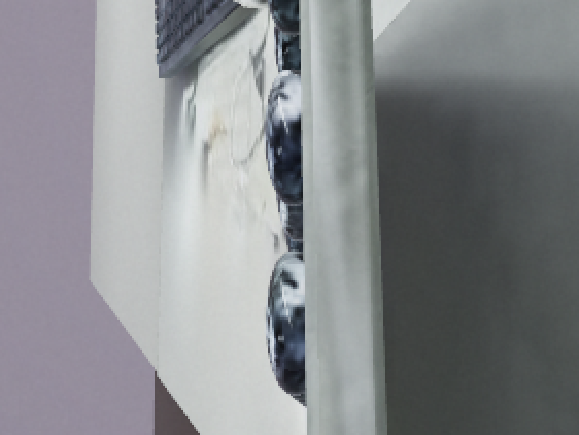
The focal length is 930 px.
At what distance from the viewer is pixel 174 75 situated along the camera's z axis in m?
1.04

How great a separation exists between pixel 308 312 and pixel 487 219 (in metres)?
0.12

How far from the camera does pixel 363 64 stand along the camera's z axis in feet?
0.29

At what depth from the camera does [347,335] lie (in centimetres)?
8.4

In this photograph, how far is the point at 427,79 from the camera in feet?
0.77

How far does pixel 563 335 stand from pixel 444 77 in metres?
0.08

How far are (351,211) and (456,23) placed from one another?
145 millimetres

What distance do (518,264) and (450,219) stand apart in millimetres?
34

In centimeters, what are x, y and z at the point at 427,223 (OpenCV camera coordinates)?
(3.5, 0.2, 23.4)

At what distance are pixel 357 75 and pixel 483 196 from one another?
0.401ft

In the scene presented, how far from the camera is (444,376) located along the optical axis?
0.22 m

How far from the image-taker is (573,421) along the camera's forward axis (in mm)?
171

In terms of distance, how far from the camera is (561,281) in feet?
0.57

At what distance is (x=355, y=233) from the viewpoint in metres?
0.09

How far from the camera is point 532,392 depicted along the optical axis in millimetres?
185

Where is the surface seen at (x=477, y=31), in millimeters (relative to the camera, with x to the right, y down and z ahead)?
(43, -42, 210)

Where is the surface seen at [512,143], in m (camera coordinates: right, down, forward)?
(0.047, -0.016, 0.194)

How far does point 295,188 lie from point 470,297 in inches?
4.76
